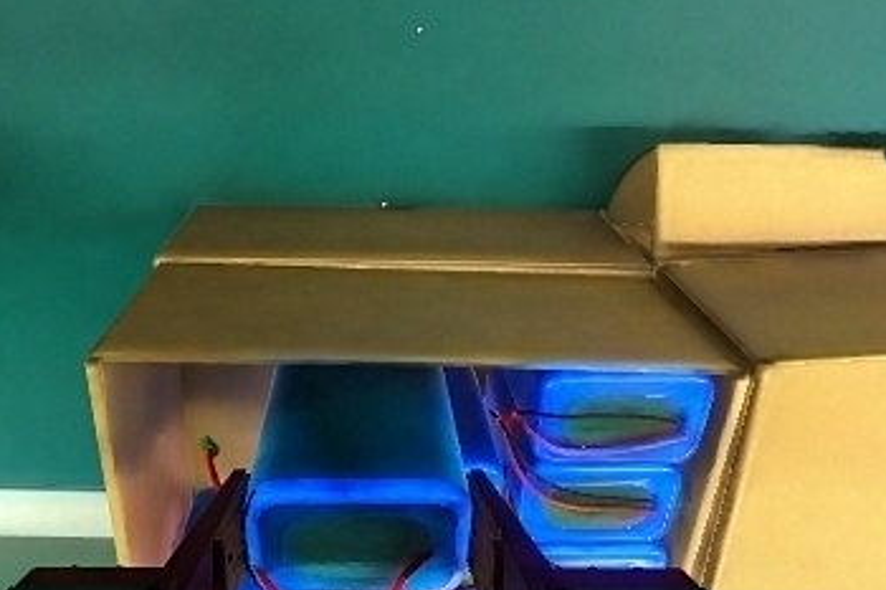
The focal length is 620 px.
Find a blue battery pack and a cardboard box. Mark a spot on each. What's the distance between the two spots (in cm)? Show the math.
Blue battery pack: at (391, 474), depth ≈ 15.4 cm
Cardboard box: at (416, 249), depth ≈ 27.0 cm
Difference across the image ≈ 6.3 cm
Depth difference = 27.0 - 15.4 = 11.6 cm
Total distance = sqrt(difference across the image^2 + depth difference^2) = sqrt(6.3^2 + 11.6^2) = 13.2 cm
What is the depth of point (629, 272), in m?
0.26
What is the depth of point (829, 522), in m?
0.22
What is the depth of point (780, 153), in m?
0.26
